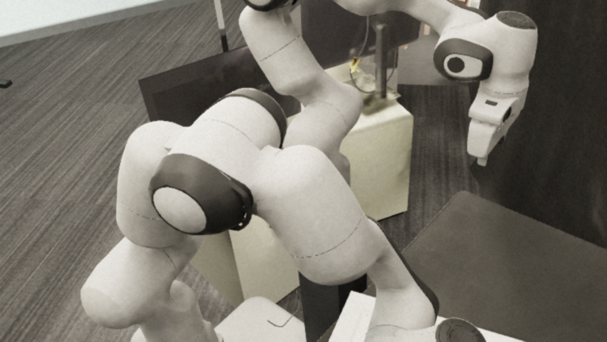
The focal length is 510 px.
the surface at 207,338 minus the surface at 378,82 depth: -1.18 metres
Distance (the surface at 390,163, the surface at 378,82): 0.35 metres
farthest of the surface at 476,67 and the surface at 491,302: The surface at 491,302
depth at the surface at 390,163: 2.24 metres
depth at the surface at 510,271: 1.22 metres
